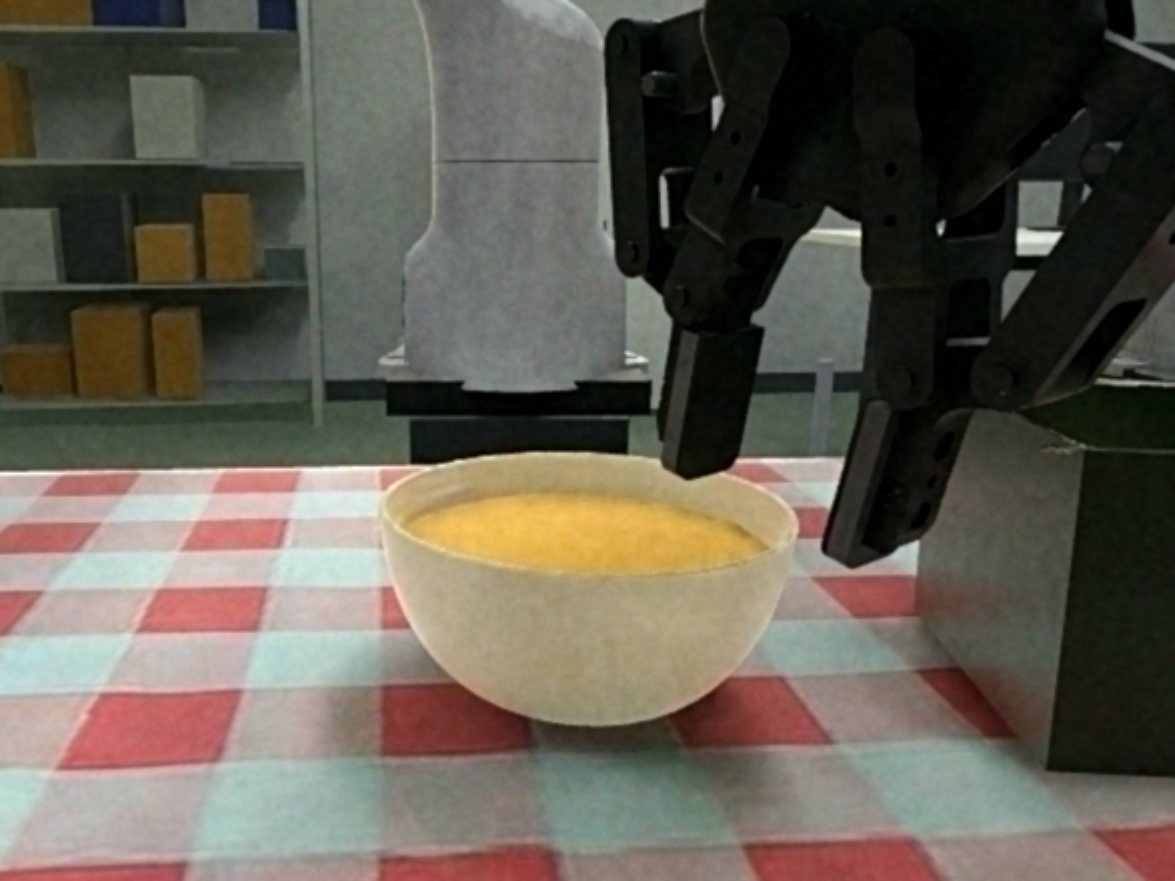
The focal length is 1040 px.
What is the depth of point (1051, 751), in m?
0.26
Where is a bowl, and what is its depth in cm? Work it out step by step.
Position in the image: (669, 617)
Edge pixels: (394, 588), (782, 588)
Apparent size = 782 − 394 = 388 px
True size ≈ 9.8 cm
Depth = focal length × true size / apparent size = 1040 × 9.8 / 388 = 26.3 cm
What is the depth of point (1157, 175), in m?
0.16
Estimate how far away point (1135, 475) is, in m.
0.24
